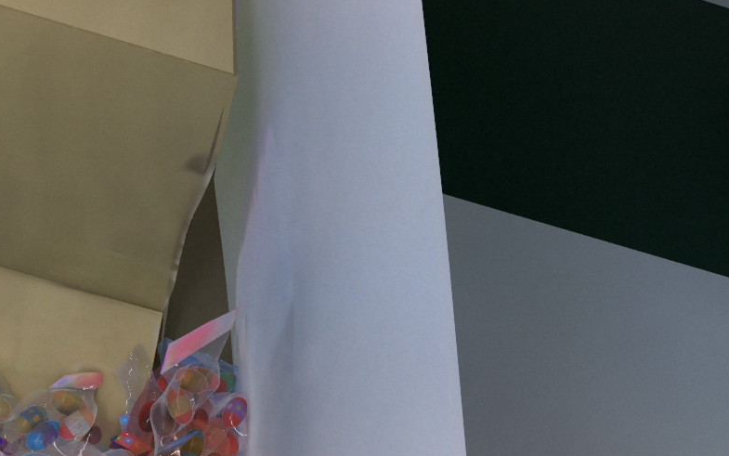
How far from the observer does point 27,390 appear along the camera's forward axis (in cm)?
99.7

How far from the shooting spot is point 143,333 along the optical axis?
3.254 feet

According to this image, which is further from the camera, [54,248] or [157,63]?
[54,248]

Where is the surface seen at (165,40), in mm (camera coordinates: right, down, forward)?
(-192, -181, 751)

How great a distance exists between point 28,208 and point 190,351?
25.9 centimetres

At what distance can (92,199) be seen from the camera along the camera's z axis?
0.867 meters

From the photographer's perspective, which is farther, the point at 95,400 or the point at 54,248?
the point at 95,400

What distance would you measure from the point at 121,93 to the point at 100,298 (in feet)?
1.052

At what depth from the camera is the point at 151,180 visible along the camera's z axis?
33.21 inches

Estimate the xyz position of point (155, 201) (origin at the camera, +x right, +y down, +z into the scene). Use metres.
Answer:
(-0.231, -0.030, 0.858)

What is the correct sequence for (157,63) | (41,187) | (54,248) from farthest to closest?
(54,248) > (41,187) > (157,63)

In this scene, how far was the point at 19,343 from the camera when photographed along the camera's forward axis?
987 mm

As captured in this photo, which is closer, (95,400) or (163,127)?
(163,127)

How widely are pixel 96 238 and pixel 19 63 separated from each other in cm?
22.7

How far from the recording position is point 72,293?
0.983 metres

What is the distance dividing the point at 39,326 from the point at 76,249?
13.8 centimetres

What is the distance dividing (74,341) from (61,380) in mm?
53

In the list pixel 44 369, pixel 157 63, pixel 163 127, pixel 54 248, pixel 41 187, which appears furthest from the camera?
pixel 44 369

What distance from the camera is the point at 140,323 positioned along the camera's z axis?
99.0cm

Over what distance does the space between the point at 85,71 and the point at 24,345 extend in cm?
41.1

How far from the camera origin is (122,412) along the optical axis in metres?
1.000

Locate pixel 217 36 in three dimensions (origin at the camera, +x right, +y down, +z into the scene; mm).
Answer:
(-145, -189, 771)

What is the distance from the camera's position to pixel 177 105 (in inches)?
30.64
